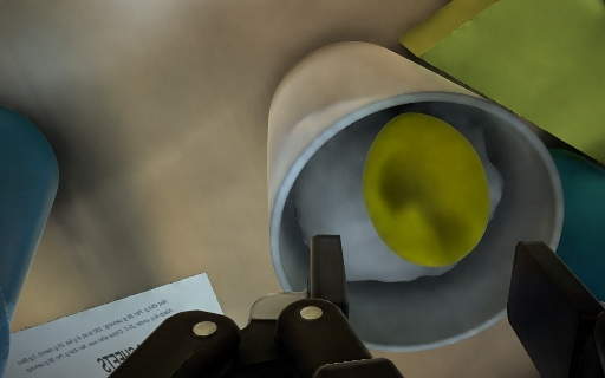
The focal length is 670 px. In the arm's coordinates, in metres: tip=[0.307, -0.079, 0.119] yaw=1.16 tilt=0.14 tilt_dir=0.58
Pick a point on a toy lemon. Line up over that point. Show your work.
Toy lemon: at (405, 173)
Going straight down, the gripper lands at: (393, 214)
Gap right in the image ≈ 0.003 m
Gap up in the image ≈ 0.013 m
Image right, in the arm's axes = (cos(yaw), sin(yaw)) = (cos(1.16), sin(1.16)) = (0.399, 0.917)
Image up, in the arm's axes = (-sin(yaw), cos(yaw)) = (-0.917, 0.399)
Move = gap right × image right + gap up × image up = 0.003 × (0.399, 0.917) + 0.013 × (-0.917, 0.399) = (-0.011, 0.008) m
Target = tip + move = (0.307, -0.079) + (-0.011, 0.008) = (0.296, -0.071) m
Length of the move = √((-0.011)² + 0.008²) = 0.014 m
Already lined up (within 0.02 m)? 0.014 < 0.02, so yes
